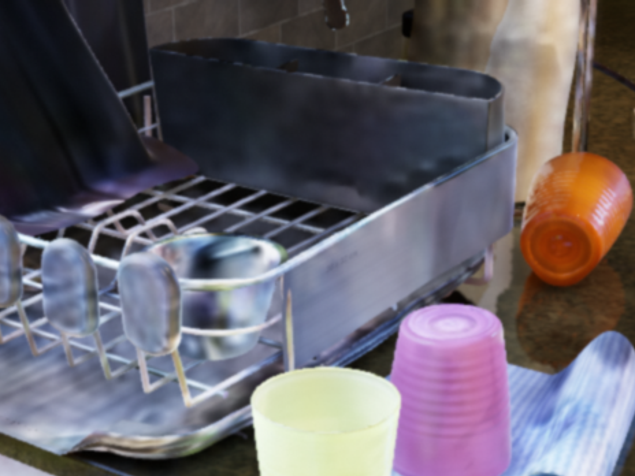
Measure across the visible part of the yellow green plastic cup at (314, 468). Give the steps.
Actual size ≈ 6.6 cm
Edge pixels: (260, 468), (391, 468)
Size in the image = 391 - 260 = 131 px
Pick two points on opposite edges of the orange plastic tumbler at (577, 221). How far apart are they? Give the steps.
Actual size ≈ 7.5 cm
Edge pixels: (528, 191), (613, 243)
Size in the image = √((613 - 528)² + (243 - 191)²) = 100 px
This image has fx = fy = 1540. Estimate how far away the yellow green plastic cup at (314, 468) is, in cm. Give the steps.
Distance from the camera = focal length × actual size / size in the image = 1540 × 6.6 / 131 = 77.6 cm
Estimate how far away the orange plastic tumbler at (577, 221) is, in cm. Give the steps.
Distance from the camera = focal length × actual size / size in the image = 1540 × 7.5 / 100 = 115.5 cm
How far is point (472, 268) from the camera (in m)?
1.082
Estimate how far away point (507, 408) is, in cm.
86.5
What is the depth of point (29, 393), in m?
0.973
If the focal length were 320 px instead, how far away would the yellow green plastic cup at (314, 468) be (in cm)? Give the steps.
Distance from the camera = focal length × actual size / size in the image = 320 × 6.6 / 131 = 16.1 cm
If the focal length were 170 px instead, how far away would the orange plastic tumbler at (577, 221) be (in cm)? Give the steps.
Distance from the camera = focal length × actual size / size in the image = 170 × 7.5 / 100 = 12.8 cm
